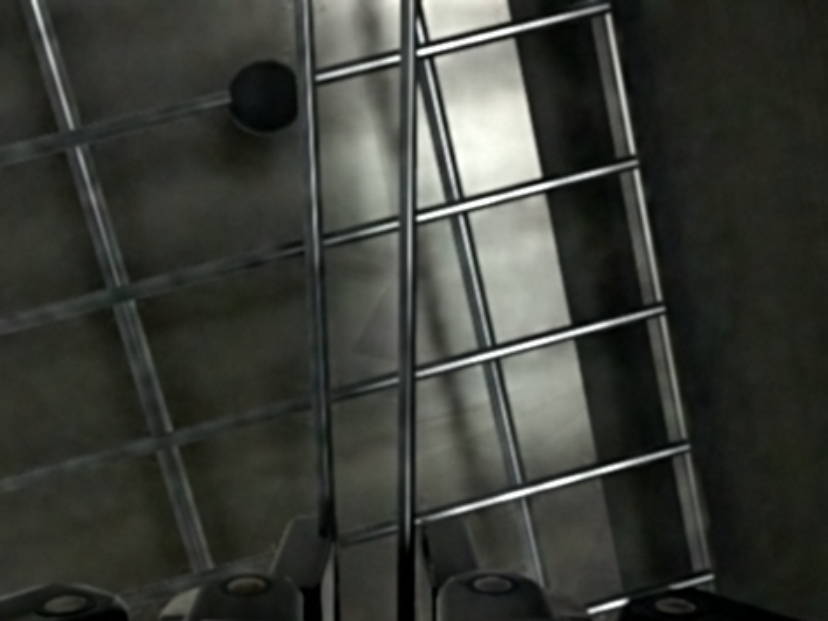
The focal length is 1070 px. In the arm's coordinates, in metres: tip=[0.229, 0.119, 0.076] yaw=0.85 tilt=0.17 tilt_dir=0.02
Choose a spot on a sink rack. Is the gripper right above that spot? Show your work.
Sink rack: at (630, 130)
Where the gripper would land: (337, 455)
Gap right in the picture: about 0.050 m
Gap up in the picture: about 0.065 m
Picture right, in the arm's axes = (cos(yaw), sin(yaw)) = (cos(0.85), sin(0.85)) = (0.660, 0.751)
Picture up, in the arm's axes = (-sin(yaw), cos(yaw)) = (-0.751, 0.660)
Move = gap right * picture right + gap up * picture up = 0.050 * (0.660, 0.751) + 0.065 * (-0.751, 0.660) = (-0.016, 0.080) m
Goal = tip + move = (0.229, 0.119) + (-0.016, 0.080) = (0.213, 0.199) m
Length of the move = sqrt((-0.016)^2 + 0.080^2) = 0.082 m
Lined up (within 0.02 m)? 0.082 >= 0.02, so no
